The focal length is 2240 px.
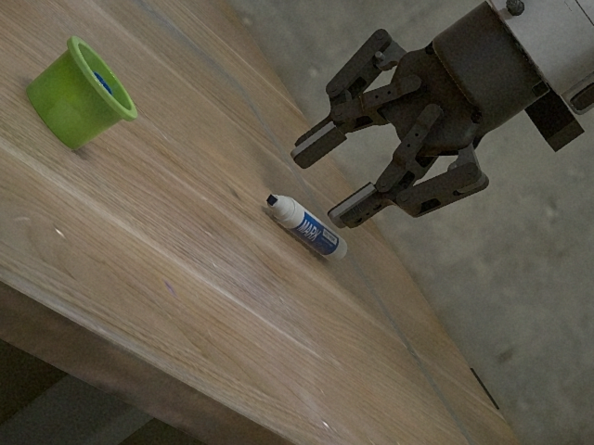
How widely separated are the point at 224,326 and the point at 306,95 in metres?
0.873

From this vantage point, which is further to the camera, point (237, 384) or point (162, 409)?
point (237, 384)

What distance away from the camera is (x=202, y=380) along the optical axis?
3.403 feet

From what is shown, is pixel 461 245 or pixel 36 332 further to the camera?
pixel 461 245

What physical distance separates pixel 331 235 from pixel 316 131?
73mm

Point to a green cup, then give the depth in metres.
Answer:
[71,94], 1.095 metres

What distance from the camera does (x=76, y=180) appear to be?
1.080 metres

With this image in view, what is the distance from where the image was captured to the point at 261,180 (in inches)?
61.42

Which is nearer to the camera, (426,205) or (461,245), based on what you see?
(426,205)

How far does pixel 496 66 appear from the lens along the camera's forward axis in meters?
1.475

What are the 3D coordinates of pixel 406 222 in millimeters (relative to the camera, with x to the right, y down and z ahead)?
(94, 0, 1930)

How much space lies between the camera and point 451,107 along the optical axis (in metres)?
1.502

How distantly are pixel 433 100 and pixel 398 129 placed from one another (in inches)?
1.21

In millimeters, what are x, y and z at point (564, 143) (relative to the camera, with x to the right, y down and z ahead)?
(186, -55, 1556)

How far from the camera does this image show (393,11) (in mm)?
2000

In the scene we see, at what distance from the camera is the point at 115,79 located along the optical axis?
1.135m

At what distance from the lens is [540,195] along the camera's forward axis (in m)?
1.891

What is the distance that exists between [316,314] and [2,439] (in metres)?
0.626
